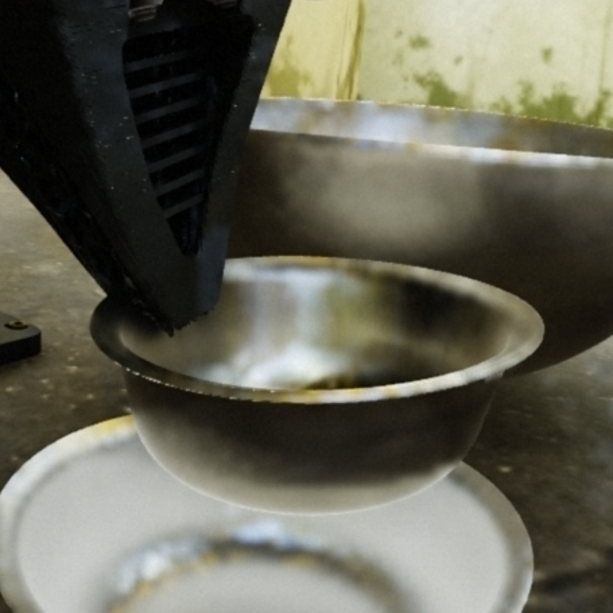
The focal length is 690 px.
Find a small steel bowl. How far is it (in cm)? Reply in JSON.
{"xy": [350, 430], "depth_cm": 8.9}
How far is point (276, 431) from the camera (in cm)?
8.8
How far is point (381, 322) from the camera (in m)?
0.153
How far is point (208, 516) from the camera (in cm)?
16.7
